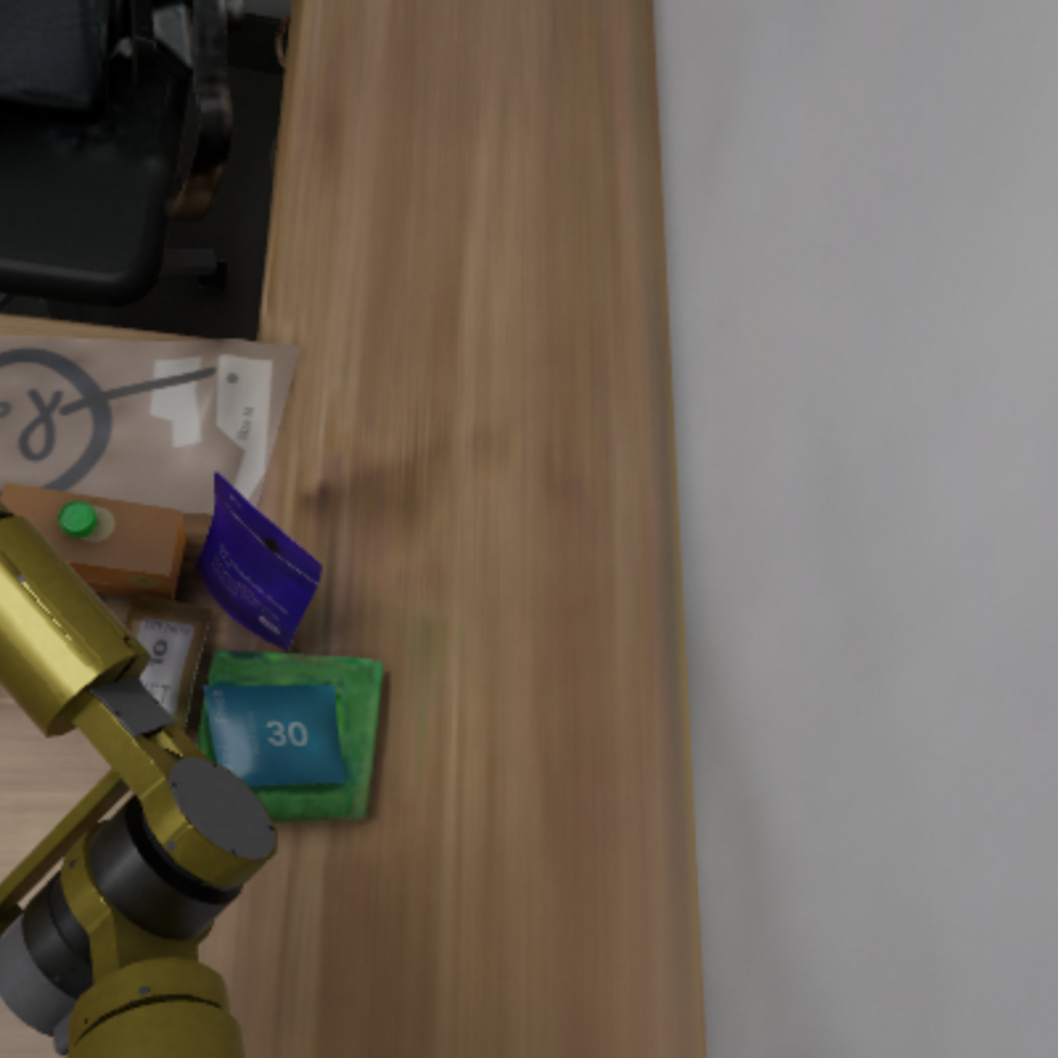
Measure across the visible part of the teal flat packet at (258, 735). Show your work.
True span: about 10.7 cm
Edges: (211, 735), (337, 735)
Span in pixels = 337 - 211 = 126 px
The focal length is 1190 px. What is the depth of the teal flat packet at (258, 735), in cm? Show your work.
Depth = focal length * true span / span in pixels = 1190 * 10.7 / 126 = 101.1 cm
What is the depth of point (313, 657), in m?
1.078
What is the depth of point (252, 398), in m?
1.178
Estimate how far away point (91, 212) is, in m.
1.571
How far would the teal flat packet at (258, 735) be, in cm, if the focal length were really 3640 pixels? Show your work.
Depth = focal length * true span / span in pixels = 3640 * 10.7 / 126 = 309.1 cm
